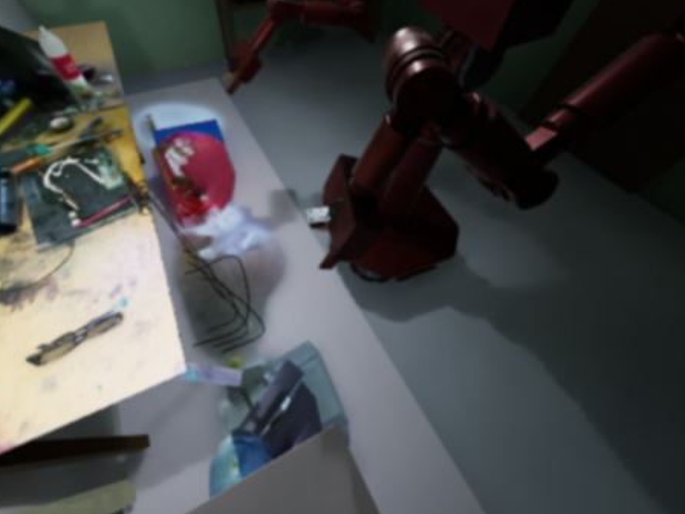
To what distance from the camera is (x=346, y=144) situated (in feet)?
6.41

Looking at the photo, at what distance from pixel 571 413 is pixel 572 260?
2.602ft

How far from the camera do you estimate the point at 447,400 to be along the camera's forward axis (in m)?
1.25

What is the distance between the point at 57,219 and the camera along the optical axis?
0.57 m

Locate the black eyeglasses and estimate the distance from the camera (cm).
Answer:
[109, 322], 49.6 cm

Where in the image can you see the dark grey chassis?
(104, 202)

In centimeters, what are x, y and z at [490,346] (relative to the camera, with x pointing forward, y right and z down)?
(139.4, 63.0, 37.4)

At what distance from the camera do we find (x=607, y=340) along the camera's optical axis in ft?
4.92

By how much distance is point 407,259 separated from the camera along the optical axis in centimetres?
127.0

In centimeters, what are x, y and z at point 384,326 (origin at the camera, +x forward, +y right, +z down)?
(135.9, 17.0, 29.6)

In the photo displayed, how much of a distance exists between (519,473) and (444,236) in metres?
0.91

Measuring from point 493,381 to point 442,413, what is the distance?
26.9cm

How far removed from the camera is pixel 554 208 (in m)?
1.89

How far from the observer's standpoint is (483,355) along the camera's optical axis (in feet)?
4.49

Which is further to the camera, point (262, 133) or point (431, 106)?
point (262, 133)

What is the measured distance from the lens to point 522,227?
5.844ft

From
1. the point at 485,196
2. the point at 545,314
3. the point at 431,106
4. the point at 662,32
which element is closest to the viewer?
the point at 431,106

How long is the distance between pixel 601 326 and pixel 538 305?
273 millimetres

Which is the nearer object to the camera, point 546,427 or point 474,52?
point 474,52
